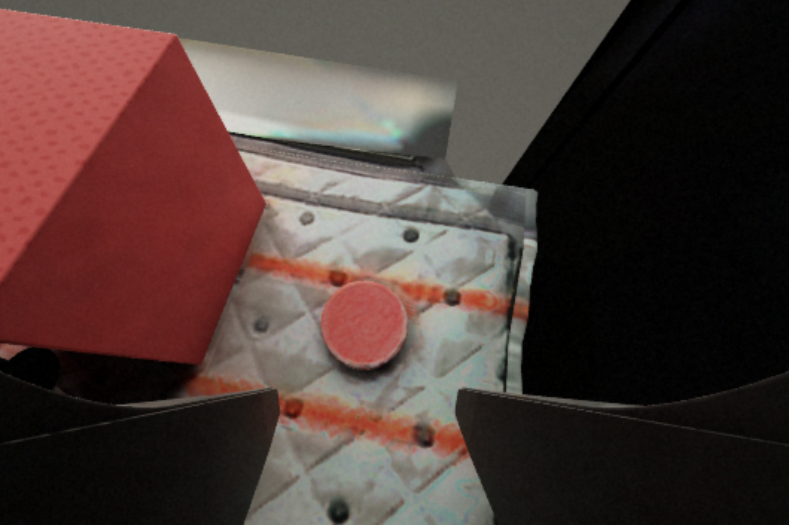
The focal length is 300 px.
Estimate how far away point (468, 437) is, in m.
0.10
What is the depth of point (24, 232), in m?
0.07
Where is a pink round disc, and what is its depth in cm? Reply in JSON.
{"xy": [359, 341], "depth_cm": 14.8}
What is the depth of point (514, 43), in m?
0.23
